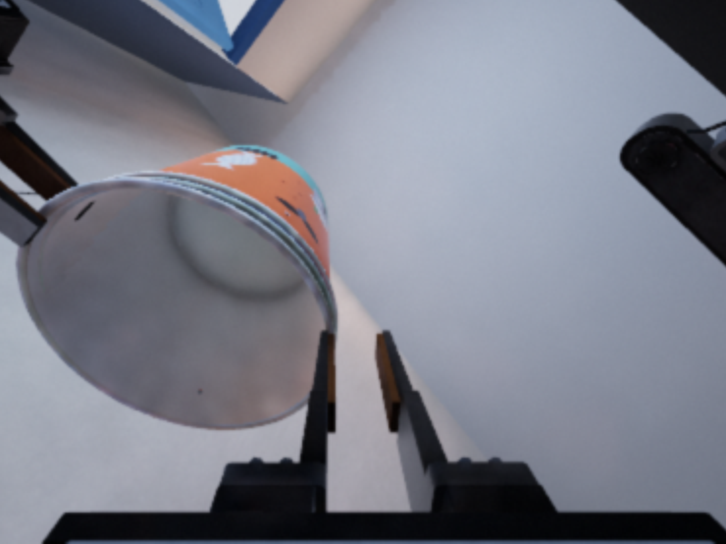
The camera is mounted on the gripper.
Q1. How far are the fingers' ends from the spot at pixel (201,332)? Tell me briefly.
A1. The fingertips are 15.9 cm from the spot at pixel (201,332).

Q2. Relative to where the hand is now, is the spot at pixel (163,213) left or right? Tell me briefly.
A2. Left.

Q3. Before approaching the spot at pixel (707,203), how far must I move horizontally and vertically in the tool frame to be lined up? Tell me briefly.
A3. Move the gripper 28.9 cm right and 4.8 cm up.

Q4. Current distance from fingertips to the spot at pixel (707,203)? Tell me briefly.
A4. Estimated at 31.9 cm.

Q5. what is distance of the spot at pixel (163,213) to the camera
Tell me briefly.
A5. 27.2 cm.

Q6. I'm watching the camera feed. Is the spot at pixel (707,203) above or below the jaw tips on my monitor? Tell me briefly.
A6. The spot at pixel (707,203) appears above the jaw tips in the image.

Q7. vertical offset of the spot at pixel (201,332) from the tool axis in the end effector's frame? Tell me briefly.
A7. It's 5.2 cm down in the gripper's frame.

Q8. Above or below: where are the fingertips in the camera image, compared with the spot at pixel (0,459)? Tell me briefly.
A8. The fingertips appear above the spot at pixel (0,459) in the camera image.

